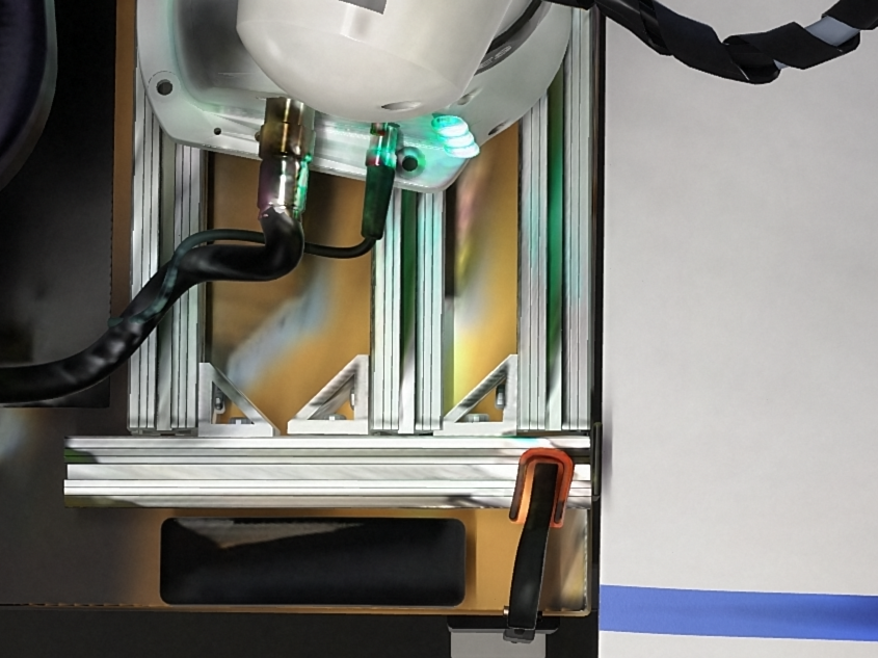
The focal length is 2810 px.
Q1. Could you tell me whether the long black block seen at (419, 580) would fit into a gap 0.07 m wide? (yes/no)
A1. Yes.

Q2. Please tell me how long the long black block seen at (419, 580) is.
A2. Roughly 0.16 m.

